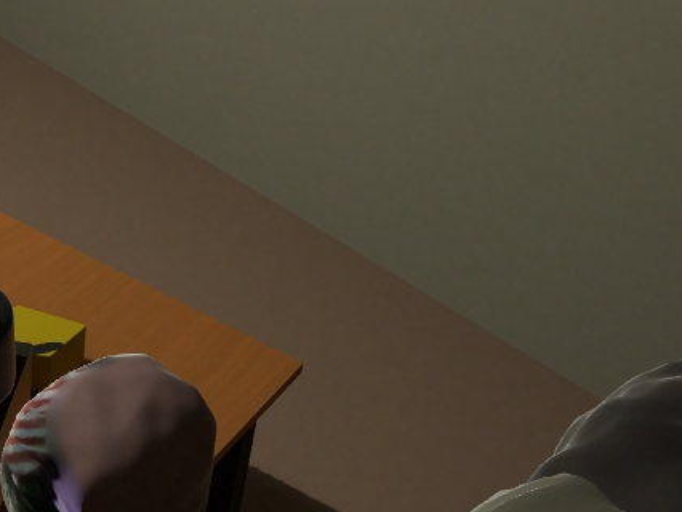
Prompt: Depth to the spot at (618,450), please. Answer in metres.
Response: 1.62

Prompt: What's the camera depth reading for the spot at (553,82)? Answer in metres.
Response: 2.40

Prompt: Estimate the distance between the camera and the spot at (114,423). Answer in metres.
Response: 1.35

